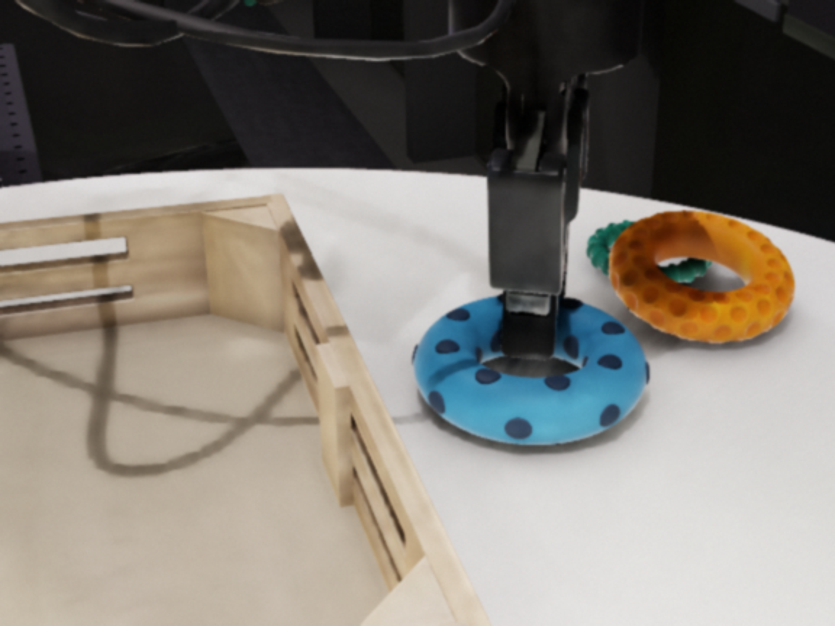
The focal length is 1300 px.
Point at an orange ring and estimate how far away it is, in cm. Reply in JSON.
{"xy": [767, 265], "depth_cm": 61.0}
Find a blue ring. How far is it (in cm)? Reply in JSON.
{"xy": [499, 405], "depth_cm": 50.3}
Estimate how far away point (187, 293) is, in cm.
58.4
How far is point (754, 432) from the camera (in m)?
0.54
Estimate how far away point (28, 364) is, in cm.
54.8
